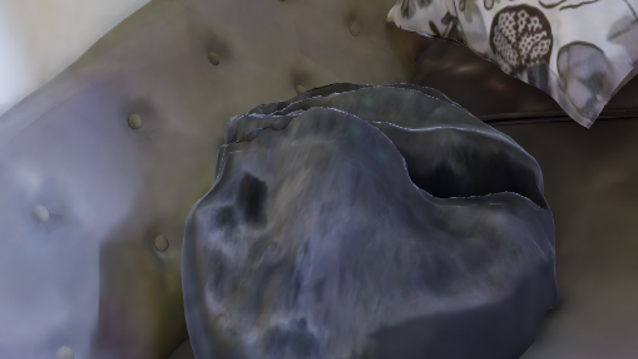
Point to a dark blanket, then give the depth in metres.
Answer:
(313, 291), 0.722 metres

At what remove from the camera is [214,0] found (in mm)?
1084

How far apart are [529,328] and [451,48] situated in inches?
25.63

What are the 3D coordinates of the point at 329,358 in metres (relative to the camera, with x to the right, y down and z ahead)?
(0.008, 0.147, 0.710)

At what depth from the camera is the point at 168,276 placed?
94.6cm

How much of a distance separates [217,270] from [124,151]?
0.783 ft

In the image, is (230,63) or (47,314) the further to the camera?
(230,63)

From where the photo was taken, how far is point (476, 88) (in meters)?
1.184

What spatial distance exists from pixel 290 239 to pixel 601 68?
0.403 meters

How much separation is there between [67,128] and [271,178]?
0.250 m

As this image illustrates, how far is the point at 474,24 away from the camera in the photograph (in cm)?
107.2

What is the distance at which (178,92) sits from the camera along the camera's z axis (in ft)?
3.299

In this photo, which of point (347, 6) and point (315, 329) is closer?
point (315, 329)

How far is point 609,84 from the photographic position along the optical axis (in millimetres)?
919

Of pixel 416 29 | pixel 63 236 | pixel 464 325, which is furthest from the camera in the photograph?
pixel 416 29

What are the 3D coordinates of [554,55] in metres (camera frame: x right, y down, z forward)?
(0.257, -0.135, 0.947)

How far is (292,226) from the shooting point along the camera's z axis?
0.747 m

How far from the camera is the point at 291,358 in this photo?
706mm
